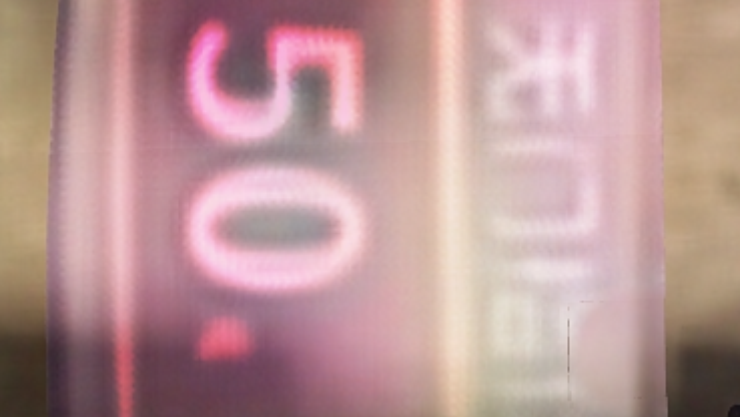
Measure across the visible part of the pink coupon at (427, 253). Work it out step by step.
Physical size ~ 7.3 cm
Edge pixels: (46, 253), (665, 253)
Apparent size = 665 - 46 = 619 px
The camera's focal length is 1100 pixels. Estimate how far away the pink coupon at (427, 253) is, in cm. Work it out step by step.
Distance from the camera = focal length * physical size / apparent size = 1100 * 7.3 / 619 = 13.0 cm
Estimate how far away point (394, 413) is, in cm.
13.1
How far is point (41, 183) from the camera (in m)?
0.130
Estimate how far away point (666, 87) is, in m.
0.134
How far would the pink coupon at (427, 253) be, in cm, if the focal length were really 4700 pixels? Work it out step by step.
Distance from the camera = focal length * physical size / apparent size = 4700 * 7.3 / 619 = 55.4 cm
